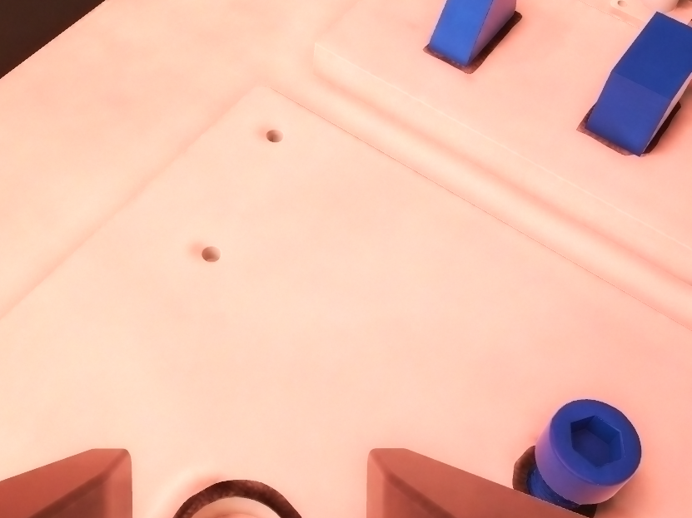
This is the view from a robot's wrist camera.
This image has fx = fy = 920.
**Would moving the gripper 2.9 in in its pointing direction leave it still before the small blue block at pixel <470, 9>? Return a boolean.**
True

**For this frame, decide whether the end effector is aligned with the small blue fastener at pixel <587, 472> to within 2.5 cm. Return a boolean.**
False

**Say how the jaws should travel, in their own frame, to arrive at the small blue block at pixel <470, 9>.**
Right 1.7 in, up 2.5 in, forward 3.7 in.

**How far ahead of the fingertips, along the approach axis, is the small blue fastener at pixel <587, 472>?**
Approx. 0.9 in.

